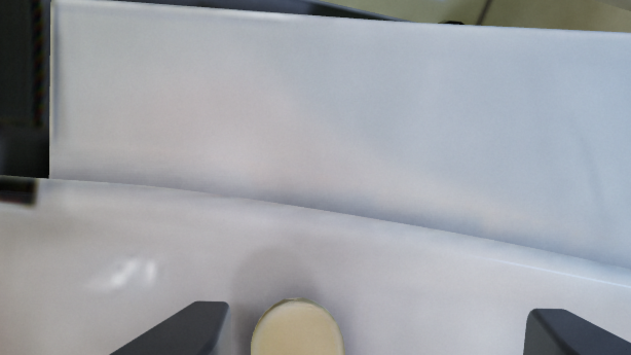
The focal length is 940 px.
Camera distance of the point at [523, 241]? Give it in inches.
Estimated at 6in.
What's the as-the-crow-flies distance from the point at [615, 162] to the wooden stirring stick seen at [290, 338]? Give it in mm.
Somewhere around 62mm.
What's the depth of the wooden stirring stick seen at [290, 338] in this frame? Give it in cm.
Around 14cm.
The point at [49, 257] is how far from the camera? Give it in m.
Estimated at 0.15m.
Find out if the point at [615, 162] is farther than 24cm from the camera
Nope.
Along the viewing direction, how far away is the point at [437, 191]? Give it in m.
0.16m or so.
